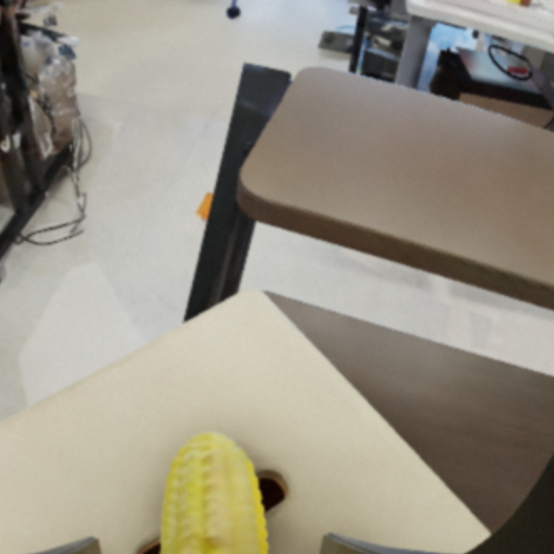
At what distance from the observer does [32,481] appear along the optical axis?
172 millimetres

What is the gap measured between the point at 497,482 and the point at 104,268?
111.3cm

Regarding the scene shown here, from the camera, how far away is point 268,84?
33.2 cm

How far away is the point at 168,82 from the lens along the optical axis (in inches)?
72.22

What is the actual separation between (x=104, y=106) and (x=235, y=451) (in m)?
1.753

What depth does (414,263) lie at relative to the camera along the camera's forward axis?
0.254 meters

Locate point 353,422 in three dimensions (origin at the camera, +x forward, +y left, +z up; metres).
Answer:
(0.203, -0.030, -0.055)

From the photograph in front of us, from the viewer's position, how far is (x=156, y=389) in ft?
0.667

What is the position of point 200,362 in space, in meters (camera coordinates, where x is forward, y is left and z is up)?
(0.213, 0.030, -0.034)

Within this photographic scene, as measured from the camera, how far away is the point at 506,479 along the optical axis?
0.307 metres

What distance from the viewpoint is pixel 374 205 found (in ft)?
0.853

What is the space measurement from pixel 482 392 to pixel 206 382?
219 millimetres

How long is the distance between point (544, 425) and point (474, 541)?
191 mm

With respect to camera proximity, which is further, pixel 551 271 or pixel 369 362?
pixel 369 362

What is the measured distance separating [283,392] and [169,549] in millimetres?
80

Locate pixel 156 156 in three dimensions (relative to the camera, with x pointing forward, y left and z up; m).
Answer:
(1.556, 0.352, 0.354)

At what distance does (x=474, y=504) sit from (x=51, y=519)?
0.788 feet

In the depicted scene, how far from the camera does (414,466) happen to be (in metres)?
0.194

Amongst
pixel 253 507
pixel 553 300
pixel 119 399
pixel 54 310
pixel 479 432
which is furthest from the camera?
pixel 54 310

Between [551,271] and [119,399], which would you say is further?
[551,271]

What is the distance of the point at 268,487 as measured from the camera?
8.58 inches

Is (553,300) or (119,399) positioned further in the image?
(553,300)

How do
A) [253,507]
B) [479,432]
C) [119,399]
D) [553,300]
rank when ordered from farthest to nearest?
[479,432], [553,300], [119,399], [253,507]
